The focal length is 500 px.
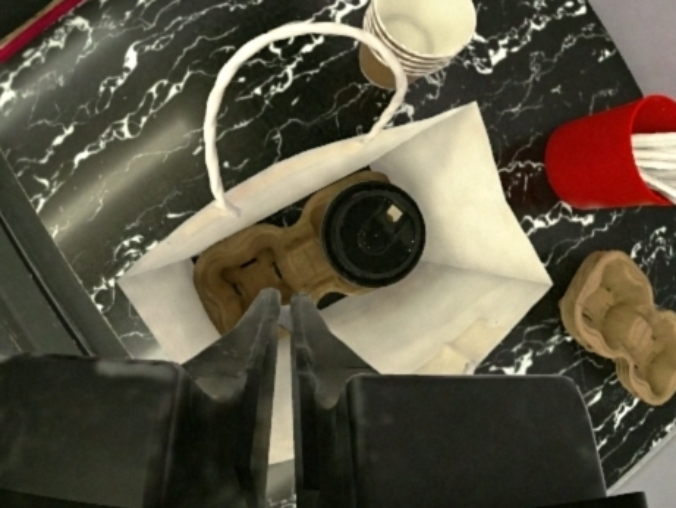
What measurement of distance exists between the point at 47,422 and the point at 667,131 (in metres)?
0.573

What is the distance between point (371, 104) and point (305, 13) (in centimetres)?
12.4

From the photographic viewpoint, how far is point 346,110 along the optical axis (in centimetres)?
50.8

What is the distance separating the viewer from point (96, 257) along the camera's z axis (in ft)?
1.560

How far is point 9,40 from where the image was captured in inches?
16.96

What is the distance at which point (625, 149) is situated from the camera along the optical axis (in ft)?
1.306

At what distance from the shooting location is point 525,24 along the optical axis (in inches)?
21.08

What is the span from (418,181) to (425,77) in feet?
0.634

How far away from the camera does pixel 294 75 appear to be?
0.499 meters

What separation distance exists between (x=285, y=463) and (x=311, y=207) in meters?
0.279

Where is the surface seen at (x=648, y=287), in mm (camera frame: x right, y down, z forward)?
(357, 31, 495)

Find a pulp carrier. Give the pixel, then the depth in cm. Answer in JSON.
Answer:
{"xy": [622, 279], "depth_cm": 50.3}

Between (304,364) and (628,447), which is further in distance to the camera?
(628,447)

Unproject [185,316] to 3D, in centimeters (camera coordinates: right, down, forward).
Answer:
(-11.0, 4.4, 34.5)

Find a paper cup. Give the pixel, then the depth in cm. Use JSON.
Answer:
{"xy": [430, 30], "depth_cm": 45.0}

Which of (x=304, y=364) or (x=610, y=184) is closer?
(x=304, y=364)

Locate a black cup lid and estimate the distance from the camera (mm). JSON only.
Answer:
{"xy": [358, 229], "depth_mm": 399}

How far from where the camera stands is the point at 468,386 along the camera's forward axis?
3.8 cm

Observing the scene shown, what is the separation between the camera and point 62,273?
1.578 ft

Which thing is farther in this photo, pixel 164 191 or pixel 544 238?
pixel 544 238
